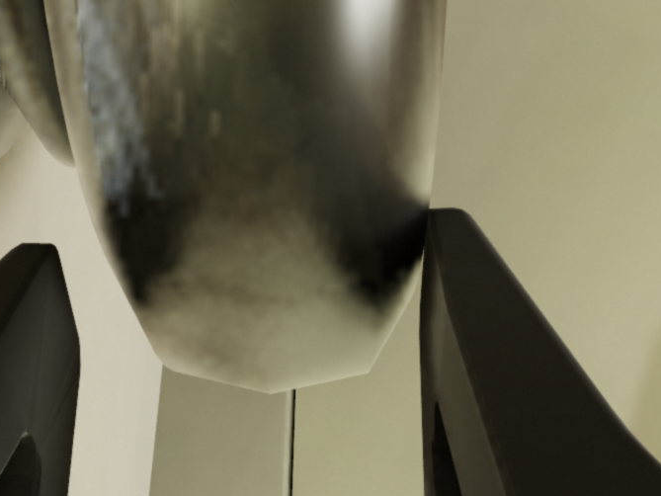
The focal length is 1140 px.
What distance separates the spot at (275, 148) from the camera?
Around 7.0cm.
the camera and the spot at (380, 148) less than 18cm apart?
Yes.
So how far away from us is the spot at (306, 132) in this picture?
Around 7.0cm.
What's the range from the camera to the spot at (485, 288)?
Around 7.4cm.
